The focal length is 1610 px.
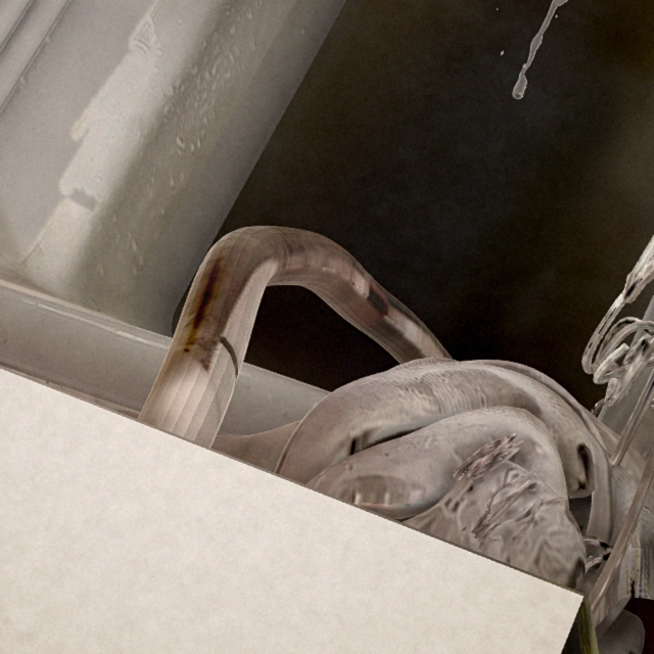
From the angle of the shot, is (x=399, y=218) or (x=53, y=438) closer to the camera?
(x=53, y=438)

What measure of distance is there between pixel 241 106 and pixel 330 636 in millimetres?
612

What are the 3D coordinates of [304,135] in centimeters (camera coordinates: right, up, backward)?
(-1.3, 10.8, -90.8)

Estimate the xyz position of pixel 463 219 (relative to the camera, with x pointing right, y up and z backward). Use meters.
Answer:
(0.075, 0.059, -0.887)

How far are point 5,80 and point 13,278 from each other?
0.313ft

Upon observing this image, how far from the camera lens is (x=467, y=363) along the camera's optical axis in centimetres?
55.2

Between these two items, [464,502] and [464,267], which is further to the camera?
[464,267]

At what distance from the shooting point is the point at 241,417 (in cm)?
64.3

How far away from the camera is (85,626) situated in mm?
294

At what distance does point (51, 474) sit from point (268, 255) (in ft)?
0.461

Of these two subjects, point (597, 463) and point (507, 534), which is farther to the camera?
point (597, 463)

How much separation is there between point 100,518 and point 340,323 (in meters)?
0.563

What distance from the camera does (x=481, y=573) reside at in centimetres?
29.8

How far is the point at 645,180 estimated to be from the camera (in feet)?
2.937

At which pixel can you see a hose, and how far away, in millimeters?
(245,265), 414 millimeters

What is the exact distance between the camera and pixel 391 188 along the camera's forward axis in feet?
2.935

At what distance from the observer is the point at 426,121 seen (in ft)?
2.990

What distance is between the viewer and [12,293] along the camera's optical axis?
66.7 cm
